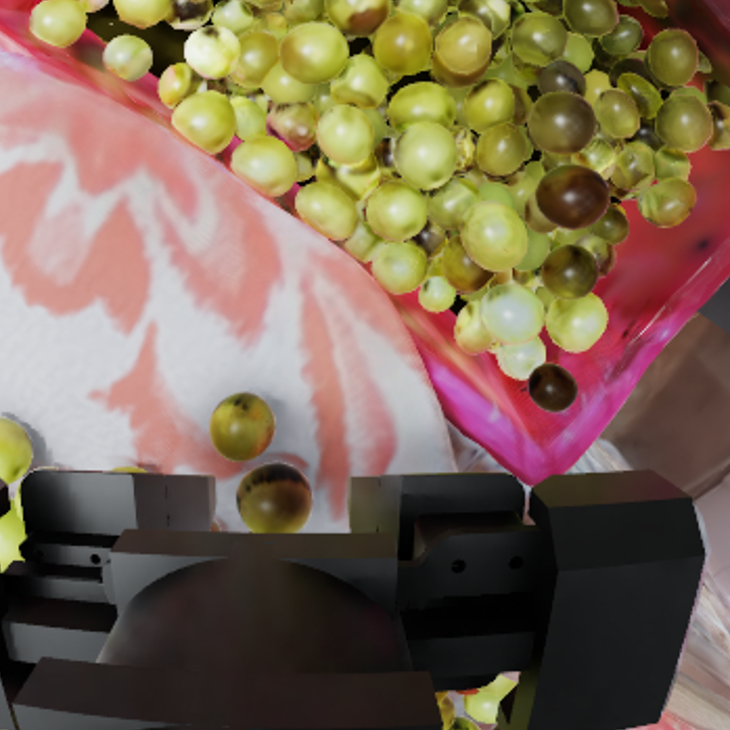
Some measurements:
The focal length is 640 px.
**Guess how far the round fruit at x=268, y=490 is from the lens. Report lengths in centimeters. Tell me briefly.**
Somewhere near 24.4 centimeters.

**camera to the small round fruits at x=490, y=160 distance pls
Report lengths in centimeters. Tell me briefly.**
Maybe 30.2 centimeters.

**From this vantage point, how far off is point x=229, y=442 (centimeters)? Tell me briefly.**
Maybe 23.5 centimeters.

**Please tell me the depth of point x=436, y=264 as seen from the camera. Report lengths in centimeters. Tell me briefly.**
About 35.0 centimeters.

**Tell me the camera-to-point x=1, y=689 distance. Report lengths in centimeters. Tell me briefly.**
10.5 centimeters from the camera.

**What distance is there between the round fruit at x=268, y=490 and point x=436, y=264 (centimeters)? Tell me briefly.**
They're about 16.8 centimeters apart.

